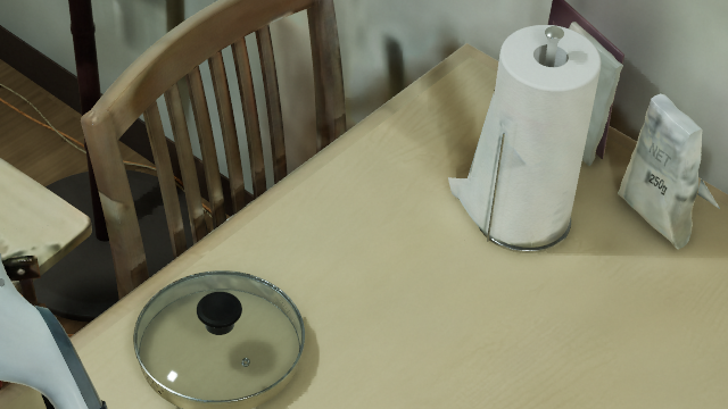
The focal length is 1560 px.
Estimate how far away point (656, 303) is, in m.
2.00
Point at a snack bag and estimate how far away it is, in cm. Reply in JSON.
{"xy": [654, 161], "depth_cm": 201.9}
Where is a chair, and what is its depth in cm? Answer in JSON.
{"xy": [135, 93], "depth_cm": 211.8}
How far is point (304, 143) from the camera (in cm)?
282.5
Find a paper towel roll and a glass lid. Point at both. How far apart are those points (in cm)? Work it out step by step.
Paper towel roll: pixel (547, 174), depth: about 194.9 cm
Glass lid: pixel (246, 355), depth: about 185.5 cm
Difference in the image plane: about 42.7 cm
Depth difference = 194.9 - 185.5 = 9.4 cm
Distance = sqrt(difference in the image plane^2 + depth difference^2) = sqrt(42.7^2 + 9.4^2) = 43.7 cm
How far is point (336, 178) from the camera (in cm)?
213.2
